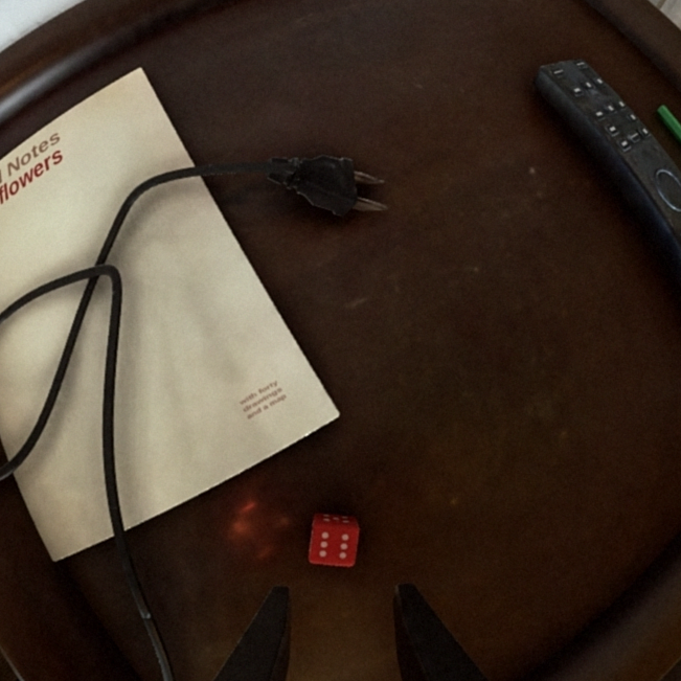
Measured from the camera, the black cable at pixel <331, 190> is 13.7 cm away.
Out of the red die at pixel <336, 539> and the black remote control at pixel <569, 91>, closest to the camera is the red die.
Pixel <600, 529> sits 13.2 cm from the camera.
